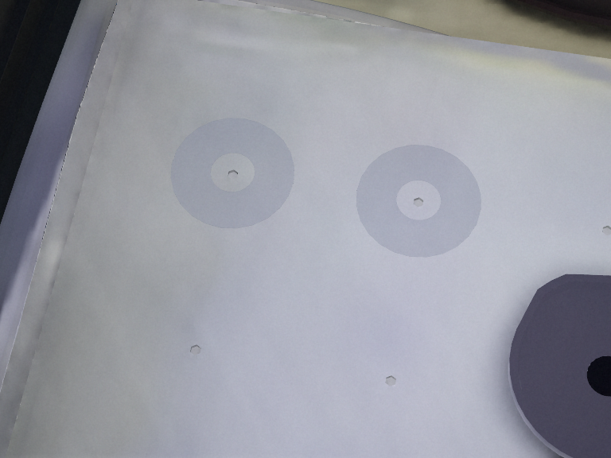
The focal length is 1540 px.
How far does the camera sit from the white panel seen at (x=239, y=208), in meters?
Answer:
0.332
What distance is pixel (x=400, y=411) from the camera at, in meters?
Answer:
0.314
Less than 0.6 m from the camera: is that where pixel (x=463, y=335) is?
Answer:
Yes
What distance separates the white panel seen at (x=239, y=208) from pixel (x=204, y=432), in meters?
Answer:
0.050
What depth does the camera see pixel (x=204, y=432) at, in meters?
Answer:
0.312
How far from pixel (x=361, y=273) is pixel (x=400, y=411), in meters?
Answer:
0.031
Find the distance between pixel (x=468, y=377) and the camera. Give it in meters.
Answer:
0.317
Pixel (x=468, y=377) from pixel (x=463, y=335), distance, in meters?
Answer:
0.009
